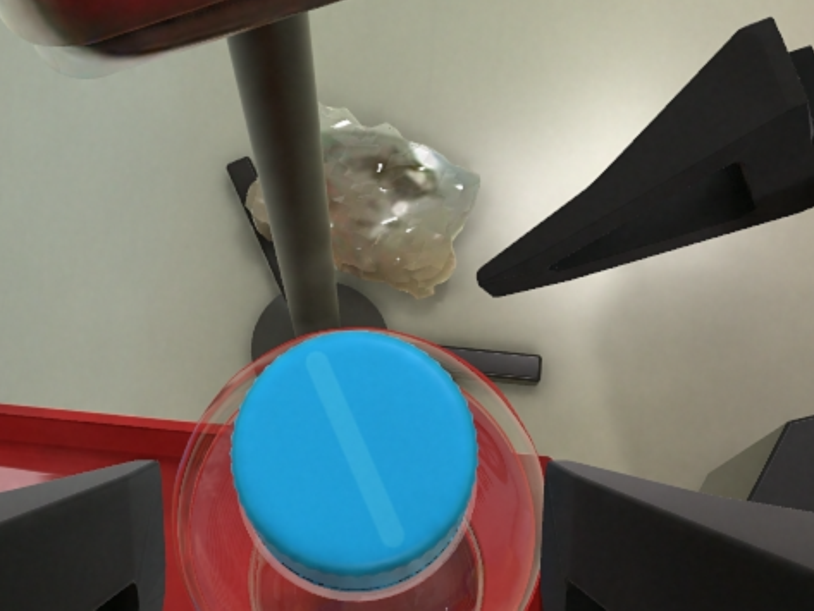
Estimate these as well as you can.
According to the wrist camera, point (x=286, y=427) sits relative to the claw's center line at 2 mm up.
To be in line with point (x=286, y=427), the fingertips should slide 8 mm to the left.
The left/right gap between the gripper fingers and point (x=400, y=541) measures 5 mm to the right.
Point (x=286, y=427) lies ahead of the gripper tips, along the gripper axis, by 18 mm.
The fingertips would draw even with point (x=400, y=541) after a forward move of 11 mm.
In the gripper frame, point (x=400, y=541)'s up/down displacement from the approach line is 8 mm down.
